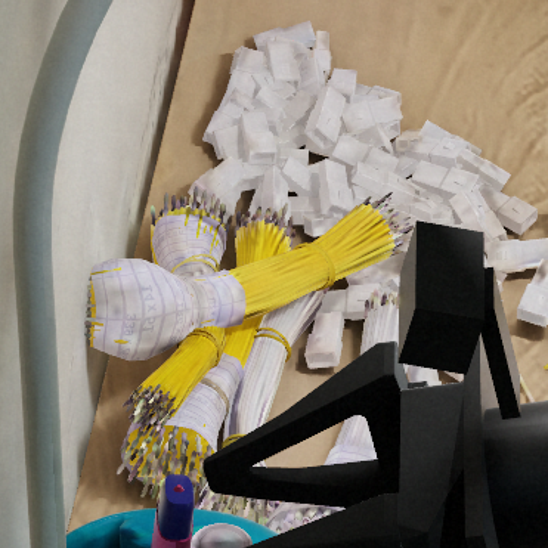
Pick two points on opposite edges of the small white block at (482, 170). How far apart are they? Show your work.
Real size ≈ 2.4 cm
Endpoints: (457, 155), (504, 184)
Size in pixels = √((504 - 457)² + (184 - 155)²) = 55 px
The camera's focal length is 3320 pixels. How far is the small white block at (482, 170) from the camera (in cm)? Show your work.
Distance from the camera = focal length · real size / size in pixels = 3320 · 2.4 / 55 = 144.9 cm
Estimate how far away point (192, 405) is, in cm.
133.4
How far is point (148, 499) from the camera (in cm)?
134.4
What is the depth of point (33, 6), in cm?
114.5
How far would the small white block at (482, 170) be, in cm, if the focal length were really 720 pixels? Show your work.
Distance from the camera = focal length · real size / size in pixels = 720 · 2.4 / 55 = 31.4 cm
